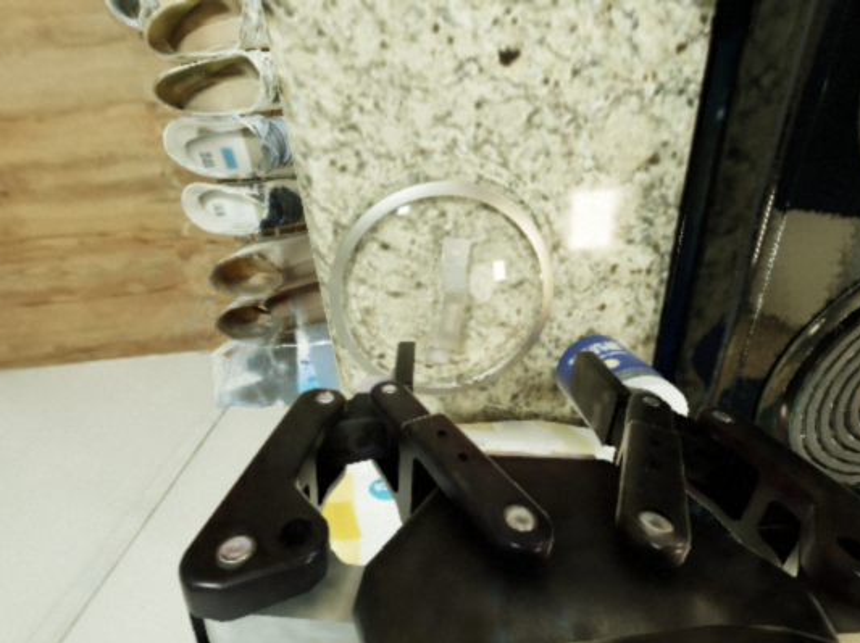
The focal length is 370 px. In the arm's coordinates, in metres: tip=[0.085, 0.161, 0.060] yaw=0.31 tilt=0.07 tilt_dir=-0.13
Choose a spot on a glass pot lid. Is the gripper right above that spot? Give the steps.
Glass pot lid: at (436, 253)
Going straight down, the gripper lands at: (462, 293)
Offset right in the image ≈ -0.017 m
Offset up in the image ≈ 0.020 m
Image right, in the arm's axes = (cos(yaw), sin(yaw)) = (cos(0.31), sin(0.31)) = (0.952, 0.305)
Image up, in the arm's axes = (-sin(yaw), cos(yaw)) = (-0.305, 0.952)
Move = offset right · image right + offset up · image up = -0.017 · (0.952, 0.305) + 0.020 · (-0.305, 0.952) = (-0.022, 0.014) m
New position = tip + move = (0.085, 0.161) + (-0.022, 0.014) = (0.063, 0.175) m
Distance to move = √((-0.022)² + 0.014²) = 0.026 m
Lined up (within 0.02 m)? 0.026 ≥ 0.02, so no
